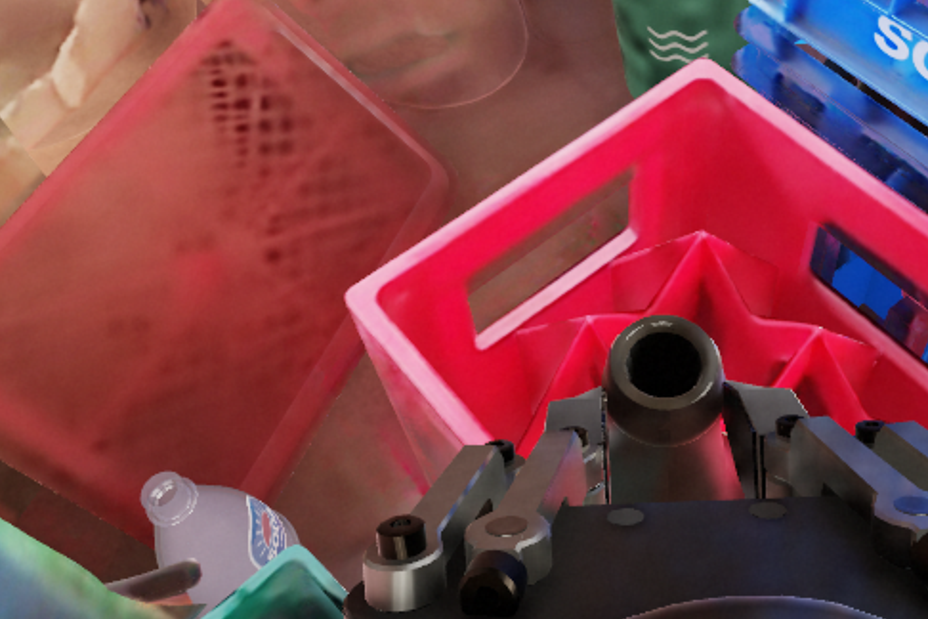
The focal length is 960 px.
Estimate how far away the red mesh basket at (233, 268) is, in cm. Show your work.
Actual size ~ 45.4 cm
Opposite edges: (34, 479), (377, 95)
Apparent size = sqrt((377 - 34)**2 + (479 - 95)**2) = 515 px
Depth = focal length * actual size / apparent size = 960 * 45.4 / 515 = 84.6 cm
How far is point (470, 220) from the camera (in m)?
0.632
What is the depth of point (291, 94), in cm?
92.1
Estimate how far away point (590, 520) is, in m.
0.138
